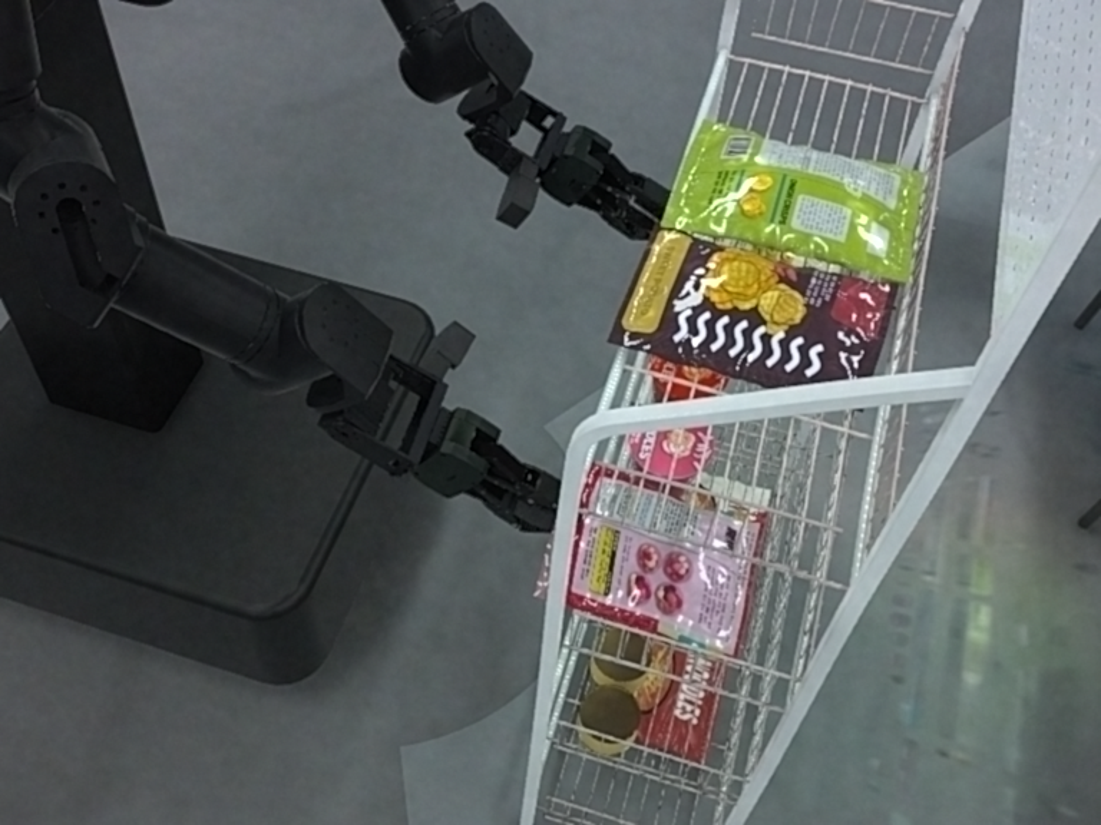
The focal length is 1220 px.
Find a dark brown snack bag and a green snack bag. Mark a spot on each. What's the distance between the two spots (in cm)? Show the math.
Dark brown snack bag: pixel (680, 280), depth ≈ 115.4 cm
Green snack bag: pixel (751, 181), depth ≈ 120.7 cm
Offset in the image plane ≈ 12.9 cm
Depth offset = 120.7 - 115.4 = 5.3 cm
Straight-line distance = sqrt(offset in the image plane^2 + depth offset^2) = sqrt(12.9^2 + 5.3^2) = 13.9 cm
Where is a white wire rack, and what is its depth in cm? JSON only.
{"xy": [1054, 235], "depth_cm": 64.8}
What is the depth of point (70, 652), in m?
1.849
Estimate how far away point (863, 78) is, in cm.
275.9
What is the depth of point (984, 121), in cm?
269.4
